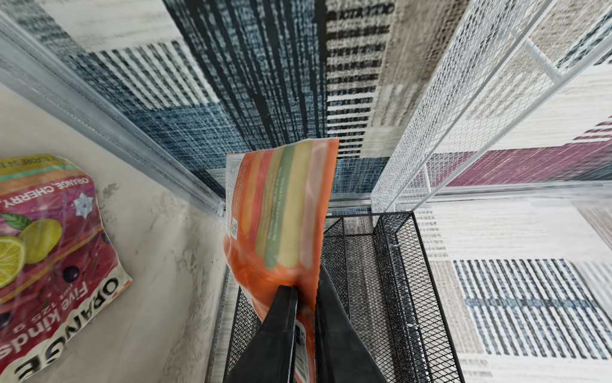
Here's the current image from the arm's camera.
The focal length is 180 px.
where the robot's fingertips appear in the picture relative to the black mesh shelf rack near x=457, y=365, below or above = above
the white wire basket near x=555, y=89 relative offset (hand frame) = right 16.3 centimeters / up 8.8 centimeters / forward 7.2 centimeters
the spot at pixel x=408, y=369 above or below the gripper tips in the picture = below
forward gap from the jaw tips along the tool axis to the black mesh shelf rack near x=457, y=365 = 2.1 centimeters
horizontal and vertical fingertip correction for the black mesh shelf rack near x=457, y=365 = right 17.2 centimeters / down 18.5 centimeters
